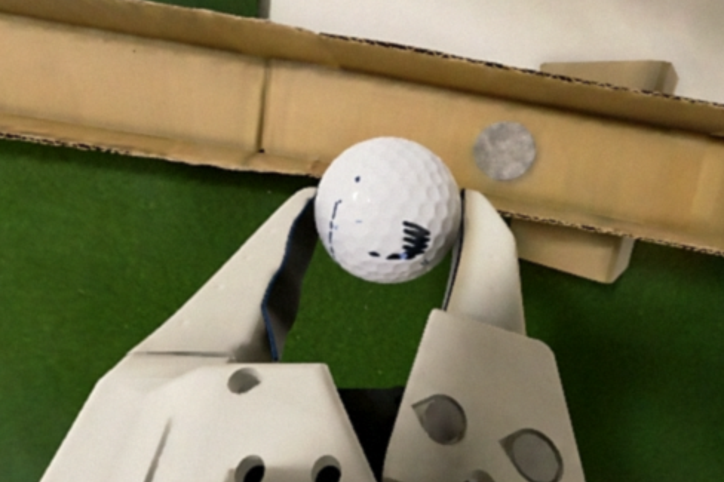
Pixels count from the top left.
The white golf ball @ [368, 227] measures 3.9 cm across.
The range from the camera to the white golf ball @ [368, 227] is 8.5 cm.
